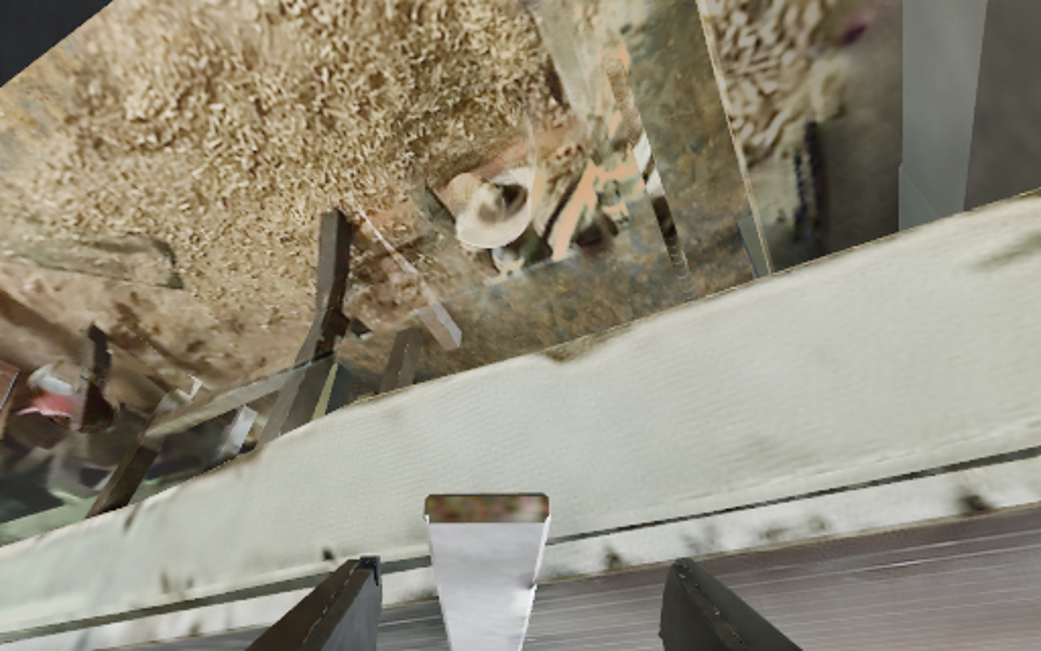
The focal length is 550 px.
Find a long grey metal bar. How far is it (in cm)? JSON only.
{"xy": [495, 546], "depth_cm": 9.5}
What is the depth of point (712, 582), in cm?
8.1
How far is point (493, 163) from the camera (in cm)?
85.2
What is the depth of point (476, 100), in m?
0.98
